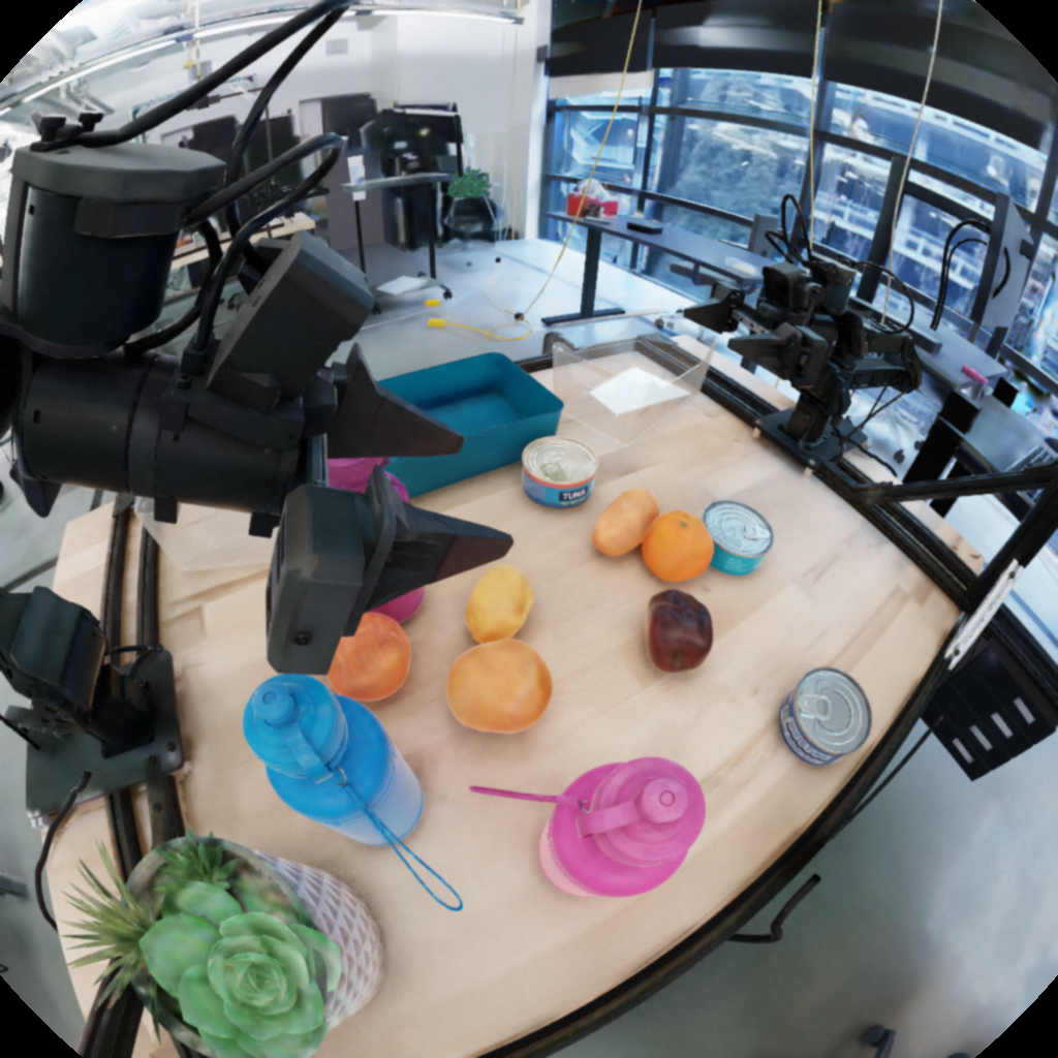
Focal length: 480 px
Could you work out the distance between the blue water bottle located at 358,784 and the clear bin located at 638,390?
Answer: 50.5 cm
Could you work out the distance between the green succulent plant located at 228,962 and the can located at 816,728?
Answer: 42.5 cm
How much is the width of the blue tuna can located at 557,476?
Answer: 8.3 cm
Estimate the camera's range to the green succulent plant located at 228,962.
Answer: 11.2 cm
